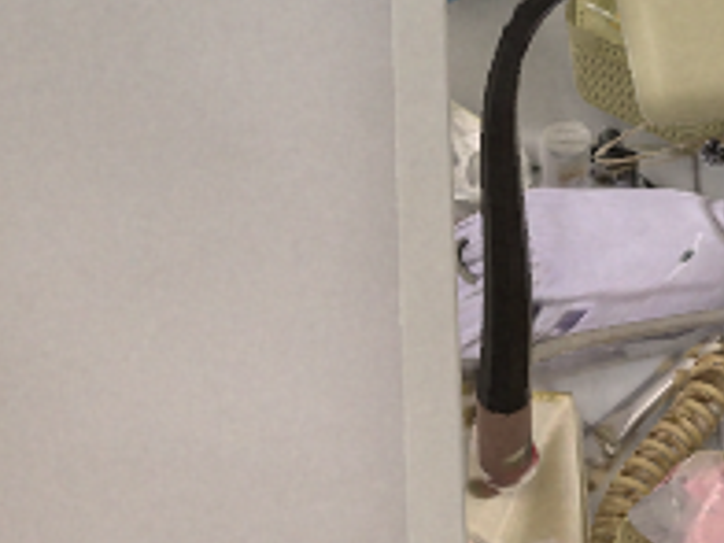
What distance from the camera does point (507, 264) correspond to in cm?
229.7

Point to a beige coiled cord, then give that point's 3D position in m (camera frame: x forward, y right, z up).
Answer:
(707,393), at (2.537, 0.212, -0.075)

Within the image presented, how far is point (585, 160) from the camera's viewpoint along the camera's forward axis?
2.62 m

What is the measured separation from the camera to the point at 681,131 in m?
2.65

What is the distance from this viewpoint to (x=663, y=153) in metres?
2.62

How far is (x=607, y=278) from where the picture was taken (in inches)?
100.32

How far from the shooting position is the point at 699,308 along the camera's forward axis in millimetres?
2576

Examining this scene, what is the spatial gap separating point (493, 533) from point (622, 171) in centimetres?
29.5

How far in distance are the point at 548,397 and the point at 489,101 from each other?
15.26 inches

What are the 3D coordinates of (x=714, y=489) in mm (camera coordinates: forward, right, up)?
(2425, 207, -128)

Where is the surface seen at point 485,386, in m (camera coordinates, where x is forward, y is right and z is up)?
(2.400, 0.072, -0.066)

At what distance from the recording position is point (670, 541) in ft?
7.84

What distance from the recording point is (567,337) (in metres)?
2.53
